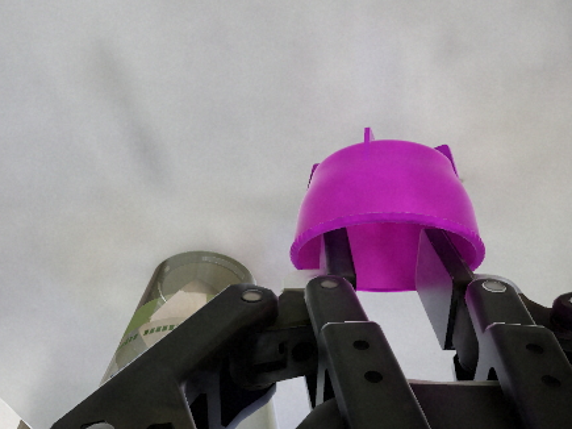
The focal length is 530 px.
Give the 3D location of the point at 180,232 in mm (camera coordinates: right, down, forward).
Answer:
(-49, 8, 247)

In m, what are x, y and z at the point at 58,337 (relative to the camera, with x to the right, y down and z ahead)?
(-0.126, 0.068, 0.294)

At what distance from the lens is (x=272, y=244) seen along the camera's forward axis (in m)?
0.252

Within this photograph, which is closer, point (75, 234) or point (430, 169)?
point (430, 169)

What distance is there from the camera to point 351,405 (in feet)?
0.271

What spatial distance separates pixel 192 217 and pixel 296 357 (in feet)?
0.427

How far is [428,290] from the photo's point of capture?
0.518 feet

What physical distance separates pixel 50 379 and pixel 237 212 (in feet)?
0.577

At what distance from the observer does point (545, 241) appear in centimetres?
25.5

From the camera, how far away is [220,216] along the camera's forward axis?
0.791 ft

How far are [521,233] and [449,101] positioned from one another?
0.279ft

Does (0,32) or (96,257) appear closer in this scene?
(0,32)

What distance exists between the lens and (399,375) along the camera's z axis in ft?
0.291

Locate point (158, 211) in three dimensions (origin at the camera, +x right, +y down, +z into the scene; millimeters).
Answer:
(-57, -1, 238)

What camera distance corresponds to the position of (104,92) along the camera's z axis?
0.661ft

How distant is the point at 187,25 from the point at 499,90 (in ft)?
0.391

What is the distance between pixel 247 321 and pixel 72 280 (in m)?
0.183

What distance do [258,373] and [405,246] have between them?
0.091 meters

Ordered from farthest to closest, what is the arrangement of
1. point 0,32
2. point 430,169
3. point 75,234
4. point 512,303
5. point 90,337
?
1. point 90,337
2. point 75,234
3. point 0,32
4. point 430,169
5. point 512,303

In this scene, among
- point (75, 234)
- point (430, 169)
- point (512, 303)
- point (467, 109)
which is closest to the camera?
point (512, 303)

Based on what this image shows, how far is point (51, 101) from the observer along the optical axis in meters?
0.204

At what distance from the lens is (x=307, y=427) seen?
0.090 meters

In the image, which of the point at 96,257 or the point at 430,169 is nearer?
the point at 430,169
